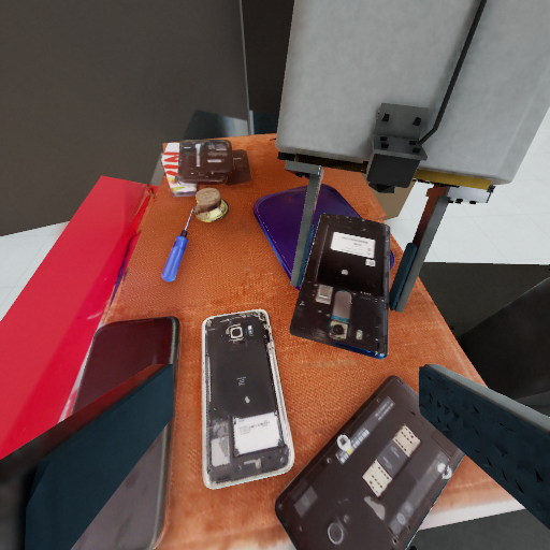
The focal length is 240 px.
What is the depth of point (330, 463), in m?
0.186
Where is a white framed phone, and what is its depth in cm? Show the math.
Pixel: (228, 453)
Edges: (201, 404), (283, 390)
Span in the image = √((283 − 201)² + (404 − 390)²) = 83 px
Physical span ≈ 7.2 cm
Distance from the camera = focal length × physical span ÷ span in the image = 240 × 7.2 ÷ 83 = 20.8 cm
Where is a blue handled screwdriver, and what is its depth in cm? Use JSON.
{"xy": [174, 252], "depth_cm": 30.4}
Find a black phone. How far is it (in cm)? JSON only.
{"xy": [351, 289], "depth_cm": 21.5}
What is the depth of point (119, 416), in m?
0.062
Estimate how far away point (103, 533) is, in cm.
16.2
